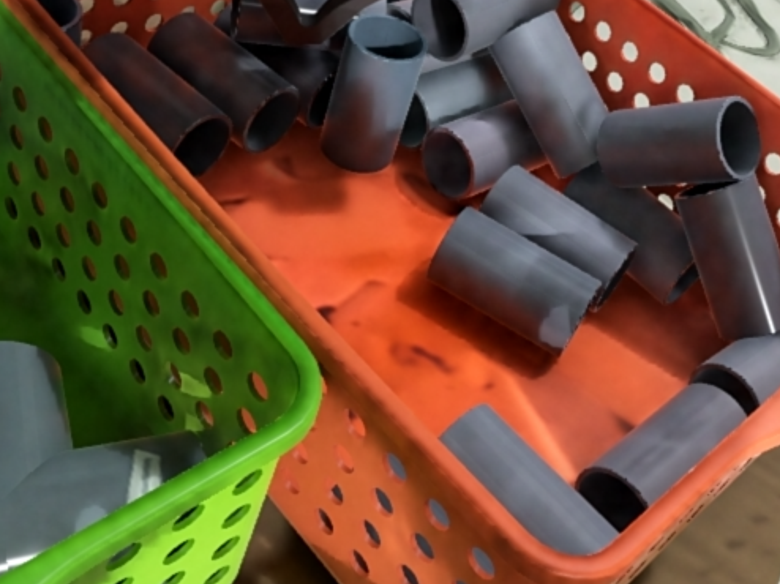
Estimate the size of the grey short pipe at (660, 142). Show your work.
True size: about 6.1 cm
Edges: (597, 146), (760, 137)
Size in pixels = sqrt((760 - 597)^2 + (146 - 137)^2) = 163 px
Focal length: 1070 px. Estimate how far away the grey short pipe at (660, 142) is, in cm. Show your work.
Depth = focal length * true size / size in pixels = 1070 * 6.1 / 163 = 40.0 cm
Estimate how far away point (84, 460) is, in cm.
26.2
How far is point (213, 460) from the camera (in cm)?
21.9
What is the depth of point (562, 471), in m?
0.35
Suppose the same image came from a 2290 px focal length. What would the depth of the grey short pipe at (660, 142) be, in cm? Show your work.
Depth = focal length * true size / size in pixels = 2290 * 6.1 / 163 = 85.7 cm
